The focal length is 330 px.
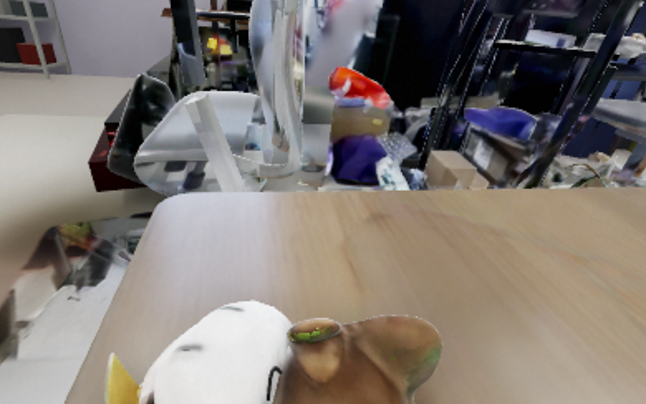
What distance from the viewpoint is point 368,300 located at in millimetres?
122

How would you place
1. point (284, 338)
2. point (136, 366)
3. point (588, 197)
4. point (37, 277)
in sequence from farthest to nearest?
point (37, 277)
point (588, 197)
point (136, 366)
point (284, 338)

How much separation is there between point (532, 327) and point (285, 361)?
101 millimetres

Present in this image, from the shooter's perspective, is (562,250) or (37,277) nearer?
(562,250)

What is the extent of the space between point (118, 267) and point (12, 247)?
41.2 centimetres

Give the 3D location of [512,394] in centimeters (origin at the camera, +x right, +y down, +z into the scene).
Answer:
(5.3, 5.5, 9.7)

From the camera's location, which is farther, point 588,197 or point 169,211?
point 588,197

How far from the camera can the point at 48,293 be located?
0.945m

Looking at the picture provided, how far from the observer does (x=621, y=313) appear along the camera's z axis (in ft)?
0.428

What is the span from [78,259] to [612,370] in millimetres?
1356

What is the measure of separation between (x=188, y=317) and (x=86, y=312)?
1.061 meters

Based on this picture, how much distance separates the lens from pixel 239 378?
2.08 inches

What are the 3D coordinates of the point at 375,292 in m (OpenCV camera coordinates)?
(0.019, 0.034, 0.126)

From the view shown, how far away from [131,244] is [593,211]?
1.222 m

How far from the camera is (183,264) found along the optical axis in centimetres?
12.7

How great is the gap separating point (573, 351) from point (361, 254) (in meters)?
0.077

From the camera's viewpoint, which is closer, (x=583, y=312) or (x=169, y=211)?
(x=583, y=312)

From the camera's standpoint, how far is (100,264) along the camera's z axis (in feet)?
3.512

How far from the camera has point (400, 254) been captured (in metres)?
0.147

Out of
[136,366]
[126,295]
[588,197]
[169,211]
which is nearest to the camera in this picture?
[136,366]

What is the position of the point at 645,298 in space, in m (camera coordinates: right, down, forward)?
(0.127, 0.039, 0.139)

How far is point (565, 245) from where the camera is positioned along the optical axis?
0.547 feet

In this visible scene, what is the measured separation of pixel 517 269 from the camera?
0.482ft
